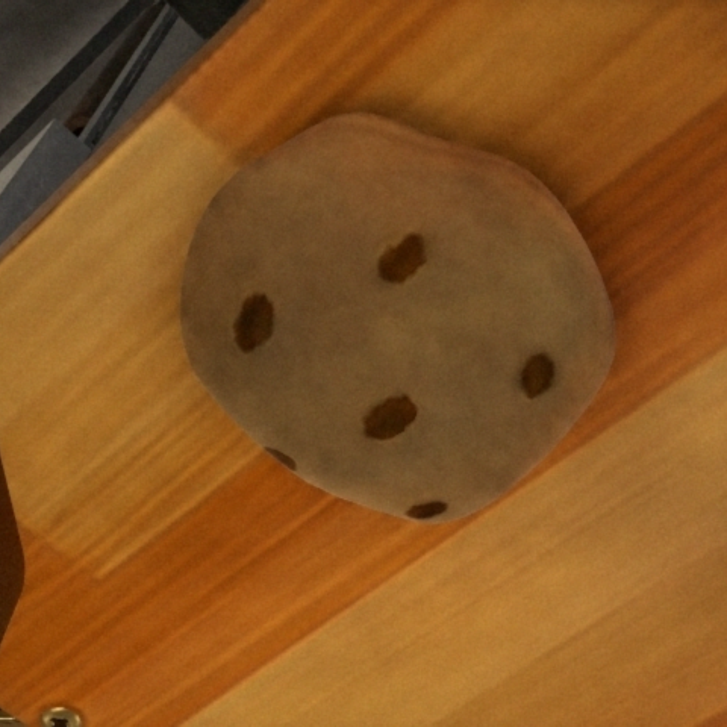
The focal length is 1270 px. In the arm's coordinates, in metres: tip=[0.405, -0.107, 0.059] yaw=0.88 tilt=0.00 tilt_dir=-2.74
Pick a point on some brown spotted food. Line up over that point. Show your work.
Brown spotted food: at (364, 261)
Spot straight below the gripper: (393, 398)
Gap right in the picture ≈ -0.002 m
Gap up in the picture ≈ 0.015 m
Picture right, in the arm's axes = (cos(yaw), sin(yaw)) = (cos(0.88), sin(0.88)) = (0.637, 0.771)
Picture up, in the arm's axes = (-sin(yaw), cos(yaw)) = (-0.771, 0.637)
Move = gap right * picture right + gap up * picture up = -0.002 * (0.637, 0.771) + 0.015 * (-0.771, 0.637) = (-0.013, 0.008) m
Goal = tip + move = (0.405, -0.107) + (-0.013, 0.008) = (0.392, -0.099) m
Distance to move = sqrt((-0.013)^2 + 0.008^2) = 0.015 m
Lined up to begin with (within 0.02 m)? 0.015 < 0.02, so yes
